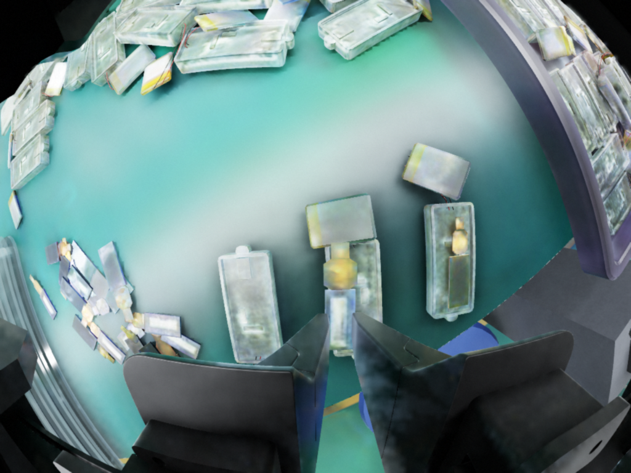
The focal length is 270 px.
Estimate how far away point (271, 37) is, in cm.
11.2
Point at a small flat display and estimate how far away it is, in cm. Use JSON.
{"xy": [344, 304], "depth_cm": 10.3}
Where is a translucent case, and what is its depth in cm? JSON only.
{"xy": [594, 108], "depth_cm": 10.3}
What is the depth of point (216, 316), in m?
0.139
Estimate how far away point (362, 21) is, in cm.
11.4
